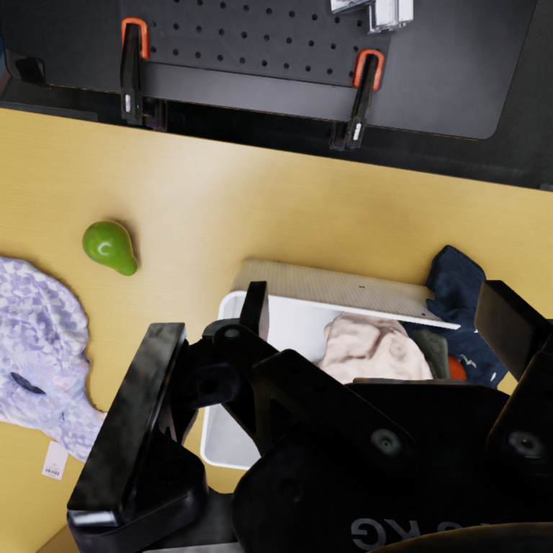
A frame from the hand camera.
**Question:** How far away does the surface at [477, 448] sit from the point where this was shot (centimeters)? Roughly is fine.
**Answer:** 8 cm

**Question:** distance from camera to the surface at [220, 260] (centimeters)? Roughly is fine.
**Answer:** 62 cm

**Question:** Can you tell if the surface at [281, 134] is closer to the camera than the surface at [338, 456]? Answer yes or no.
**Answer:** No

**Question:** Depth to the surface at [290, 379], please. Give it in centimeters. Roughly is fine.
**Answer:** 9 cm

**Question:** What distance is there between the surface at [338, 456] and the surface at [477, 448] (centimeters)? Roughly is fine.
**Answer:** 3 cm

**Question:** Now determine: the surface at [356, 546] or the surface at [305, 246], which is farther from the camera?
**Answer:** The surface at [305, 246]

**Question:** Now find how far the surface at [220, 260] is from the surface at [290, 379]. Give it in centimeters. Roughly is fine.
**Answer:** 54 cm

